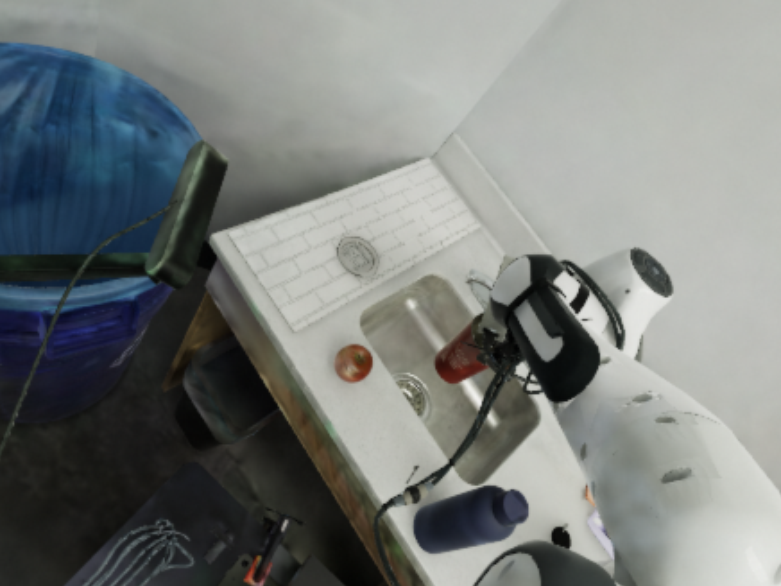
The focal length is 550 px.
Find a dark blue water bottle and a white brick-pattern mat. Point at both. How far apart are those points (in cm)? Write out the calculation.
Dark blue water bottle: pixel (457, 518), depth ≈ 78.4 cm
White brick-pattern mat: pixel (391, 224), depth ≈ 120.1 cm
Offset in the image plane ≈ 44.1 cm
Depth offset = 120.1 - 78.4 = 41.7 cm
Straight-line distance = √(offset in the image plane² + depth offset²) = √(44.1² + 41.7²) = 60.7 cm
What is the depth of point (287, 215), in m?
1.08
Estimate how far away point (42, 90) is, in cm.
111.4
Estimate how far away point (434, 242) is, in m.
1.24
